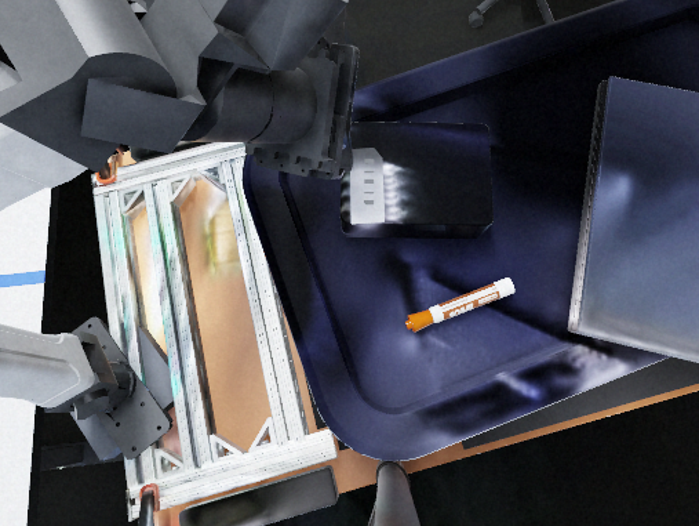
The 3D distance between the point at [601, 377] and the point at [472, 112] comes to 32.4 cm.
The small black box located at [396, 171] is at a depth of 47.9 cm.
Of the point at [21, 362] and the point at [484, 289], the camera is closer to the point at [21, 362].
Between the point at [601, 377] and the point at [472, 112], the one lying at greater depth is the point at [472, 112].
